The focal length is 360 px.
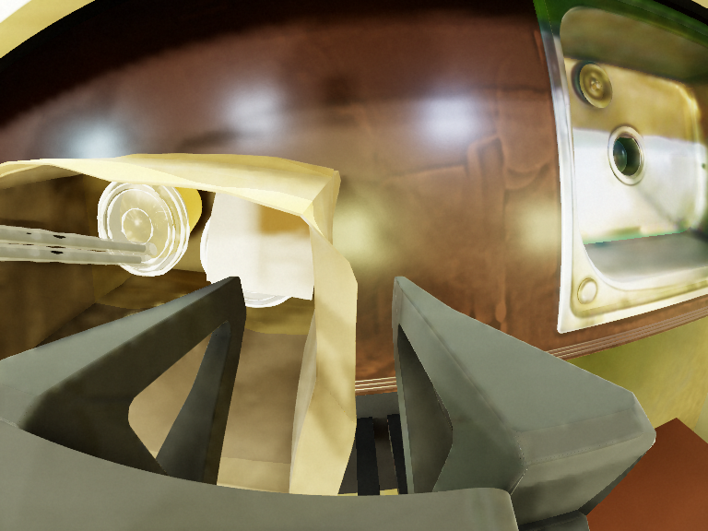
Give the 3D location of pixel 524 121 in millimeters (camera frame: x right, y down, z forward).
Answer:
(177, -150, 321)

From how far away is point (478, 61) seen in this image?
0.307m

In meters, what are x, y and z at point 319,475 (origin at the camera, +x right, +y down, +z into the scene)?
(-0.011, 0.068, 0.101)

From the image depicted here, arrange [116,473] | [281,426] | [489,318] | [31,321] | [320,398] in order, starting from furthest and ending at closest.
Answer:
[489,318]
[31,321]
[281,426]
[320,398]
[116,473]

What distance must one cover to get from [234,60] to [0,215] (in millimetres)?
259

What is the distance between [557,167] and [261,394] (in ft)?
1.163

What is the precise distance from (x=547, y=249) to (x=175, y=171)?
1.202 ft

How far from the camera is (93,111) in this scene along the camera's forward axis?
30.8 centimetres

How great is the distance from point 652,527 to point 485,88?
70.12 inches

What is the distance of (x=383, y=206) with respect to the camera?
33.9 cm

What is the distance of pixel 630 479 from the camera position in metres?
1.127

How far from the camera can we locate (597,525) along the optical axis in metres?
0.970

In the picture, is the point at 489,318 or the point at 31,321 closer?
the point at 31,321

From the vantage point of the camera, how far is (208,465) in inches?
2.87

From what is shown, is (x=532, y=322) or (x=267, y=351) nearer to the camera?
(x=267, y=351)

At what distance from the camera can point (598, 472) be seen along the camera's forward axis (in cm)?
2.9

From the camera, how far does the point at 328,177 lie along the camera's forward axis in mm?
228
